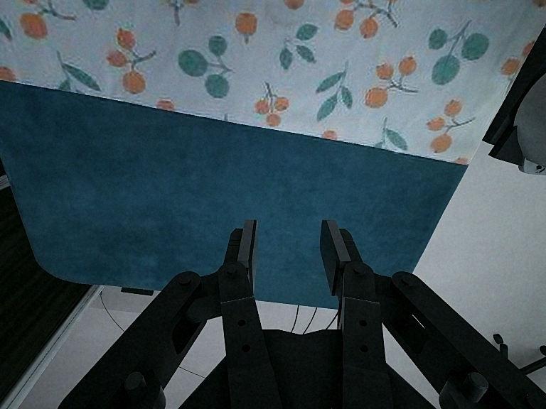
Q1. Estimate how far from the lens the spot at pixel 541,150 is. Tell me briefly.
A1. Around 37.1 centimetres.

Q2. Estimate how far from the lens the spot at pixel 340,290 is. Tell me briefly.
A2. Around 12.7 centimetres.

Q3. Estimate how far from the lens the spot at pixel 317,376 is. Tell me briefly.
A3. Around 8.3 centimetres.

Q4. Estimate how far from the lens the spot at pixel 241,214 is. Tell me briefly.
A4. Around 47.2 centimetres.

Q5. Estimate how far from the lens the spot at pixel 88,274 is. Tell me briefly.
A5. Around 53.9 centimetres.

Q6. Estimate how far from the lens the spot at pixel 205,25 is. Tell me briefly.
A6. Around 33.8 centimetres.

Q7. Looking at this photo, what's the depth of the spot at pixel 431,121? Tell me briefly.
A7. About 39.4 centimetres from the camera.

